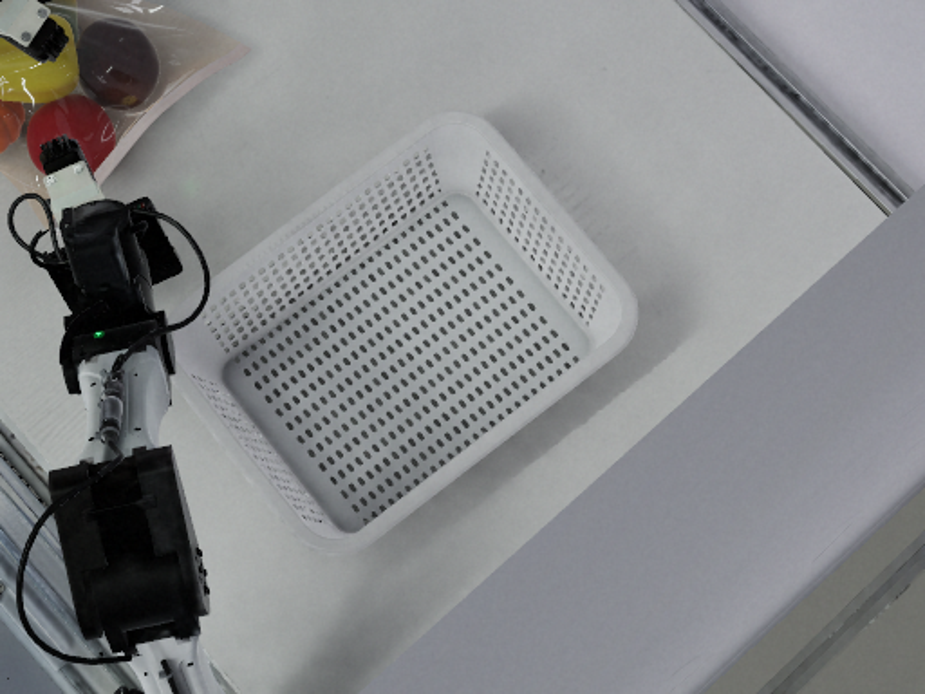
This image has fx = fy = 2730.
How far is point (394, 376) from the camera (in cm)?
238.7
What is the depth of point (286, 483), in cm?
231.2
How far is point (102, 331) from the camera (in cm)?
215.4
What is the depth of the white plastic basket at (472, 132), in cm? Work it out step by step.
Real size ≈ 35.4 cm
Opposite edges: (230, 458), (560, 204)
Size in the image = √((560 - 230)² + (458 - 204)²) = 416 px
Distance from the camera = focal length · real size / size in the image = 2730 · 35.4 / 416 = 232.3 cm
